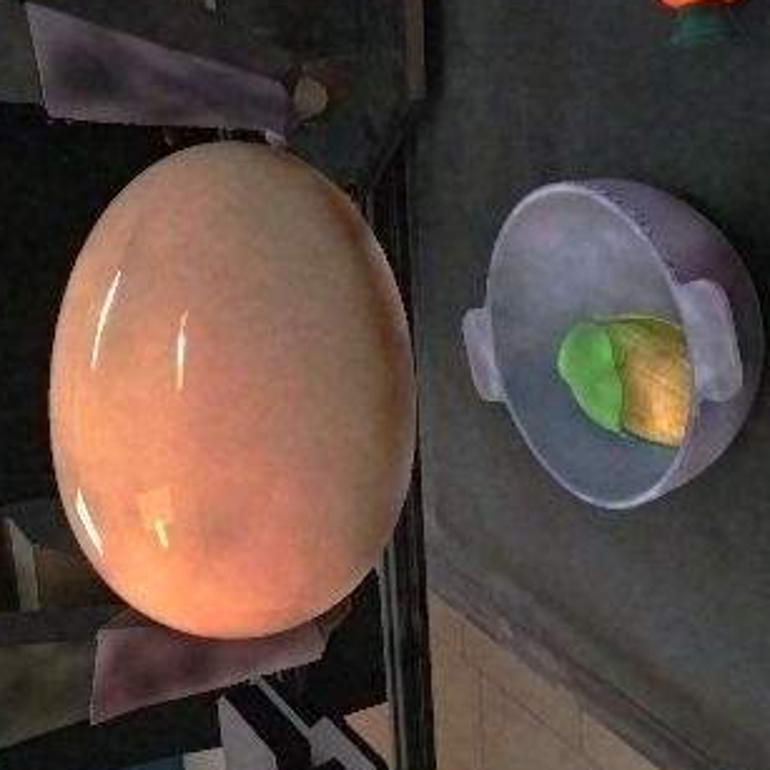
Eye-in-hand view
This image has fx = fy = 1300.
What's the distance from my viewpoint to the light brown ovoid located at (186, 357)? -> 0.134 metres
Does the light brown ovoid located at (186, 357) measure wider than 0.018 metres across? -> yes
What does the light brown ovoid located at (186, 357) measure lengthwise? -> 0.057 metres
